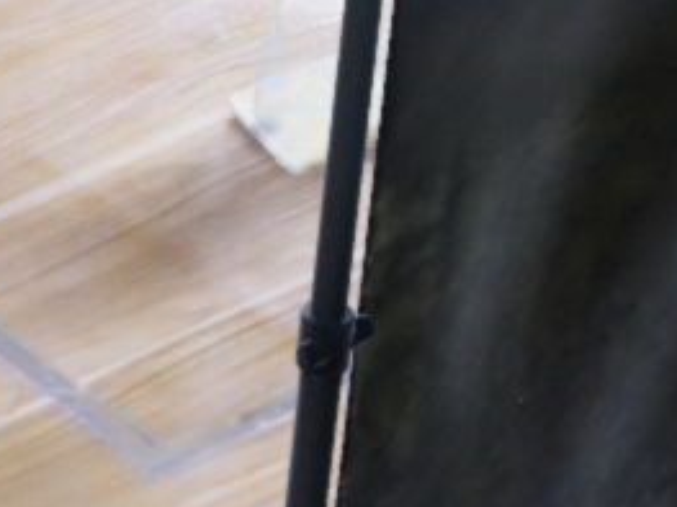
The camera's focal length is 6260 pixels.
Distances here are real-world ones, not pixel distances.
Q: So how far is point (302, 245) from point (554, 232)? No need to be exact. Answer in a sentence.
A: The distance from point (302, 245) to point (554, 232) is 0.6m.
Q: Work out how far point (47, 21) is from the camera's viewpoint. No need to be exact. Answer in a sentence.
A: Seen from the camera, point (47, 21) lies at a depth of 4.0m.
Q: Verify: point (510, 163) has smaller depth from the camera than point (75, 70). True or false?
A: True
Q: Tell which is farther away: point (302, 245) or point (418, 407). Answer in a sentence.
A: For point (302, 245) versus point (418, 407), the deeper object is point (302, 245).
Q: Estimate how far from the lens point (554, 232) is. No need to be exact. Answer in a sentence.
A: The camera is separated from point (554, 232) by 3.3m.
